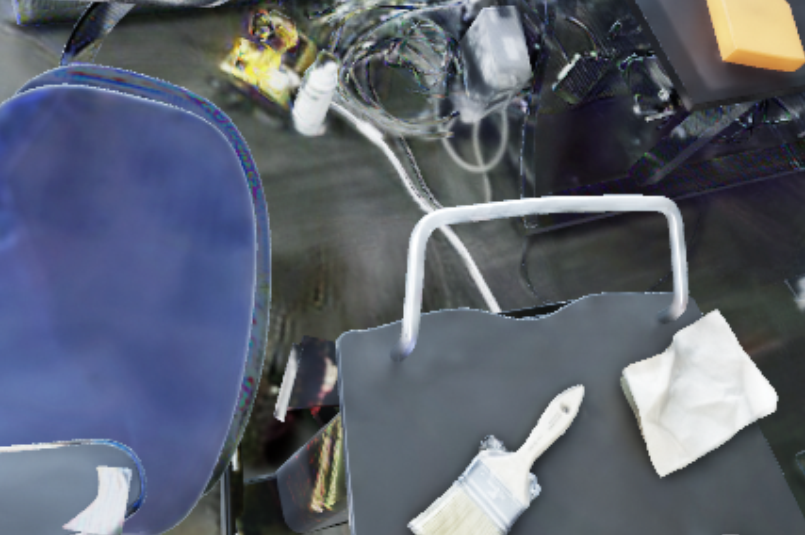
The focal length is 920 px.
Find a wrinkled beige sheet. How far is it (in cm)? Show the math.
Location: (698, 396)
Edges: (665, 351), (722, 442)
Size in the image = √((722 − 665)² + (442 − 351)²) = 107 px
Real size ≈ 9.8 cm
Distance from the camera = focal length × real size ÷ size in the image = 920 × 9.8 ÷ 107 = 84.3 cm
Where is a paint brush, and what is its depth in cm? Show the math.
Location: (502, 481)
Edges: (479, 448), (535, 498)
Size in the image = √((535 − 479)² + (498 − 448)²) = 75 px
Real size ≈ 6.2 cm
Distance from the camera = focal length × real size ÷ size in the image = 920 × 6.2 ÷ 75 = 76.1 cm
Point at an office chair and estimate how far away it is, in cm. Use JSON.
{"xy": [121, 351], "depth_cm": 90.6}
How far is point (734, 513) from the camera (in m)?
0.838
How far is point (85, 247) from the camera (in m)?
0.948
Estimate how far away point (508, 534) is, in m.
0.752
